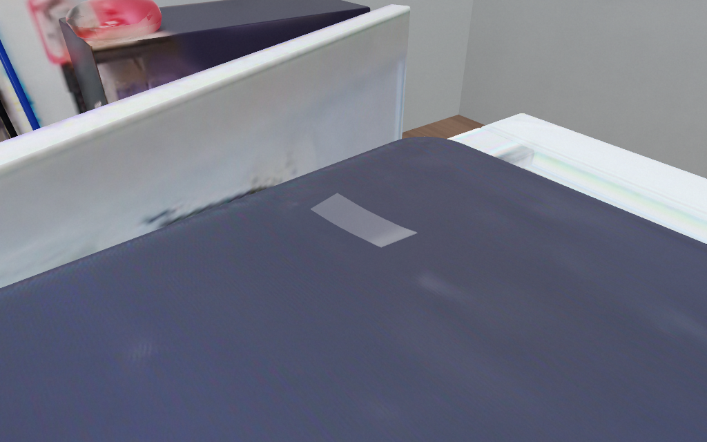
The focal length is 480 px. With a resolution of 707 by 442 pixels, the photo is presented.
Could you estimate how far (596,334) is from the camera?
11.2 cm

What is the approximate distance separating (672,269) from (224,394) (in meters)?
0.12

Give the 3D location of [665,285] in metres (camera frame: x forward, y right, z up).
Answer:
(0.126, 0.082, -0.017)

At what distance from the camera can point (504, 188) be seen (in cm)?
16.8

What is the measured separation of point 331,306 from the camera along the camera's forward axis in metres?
0.12

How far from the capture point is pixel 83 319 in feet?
0.38

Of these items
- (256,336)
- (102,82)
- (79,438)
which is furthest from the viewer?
(102,82)

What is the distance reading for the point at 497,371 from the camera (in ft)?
0.34

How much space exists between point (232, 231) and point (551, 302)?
0.301ft

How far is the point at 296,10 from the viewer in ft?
5.58

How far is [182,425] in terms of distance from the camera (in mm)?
92

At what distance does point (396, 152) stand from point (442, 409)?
0.381 feet

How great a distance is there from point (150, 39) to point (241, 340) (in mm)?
1475

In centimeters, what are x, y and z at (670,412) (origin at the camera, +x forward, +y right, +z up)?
(9.5, 6.2, -3.8)

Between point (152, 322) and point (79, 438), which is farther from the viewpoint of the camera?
point (152, 322)

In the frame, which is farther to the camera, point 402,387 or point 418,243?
point 418,243

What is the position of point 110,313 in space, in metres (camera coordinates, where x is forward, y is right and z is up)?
(0.117, -0.059, -0.022)

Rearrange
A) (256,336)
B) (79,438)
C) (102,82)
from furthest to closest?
(102,82), (256,336), (79,438)

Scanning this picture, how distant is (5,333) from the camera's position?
0.367 feet

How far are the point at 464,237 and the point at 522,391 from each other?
5.4 cm

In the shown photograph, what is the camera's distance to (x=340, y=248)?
0.457 feet

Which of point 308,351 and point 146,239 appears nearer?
point 308,351

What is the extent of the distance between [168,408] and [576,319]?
0.09m
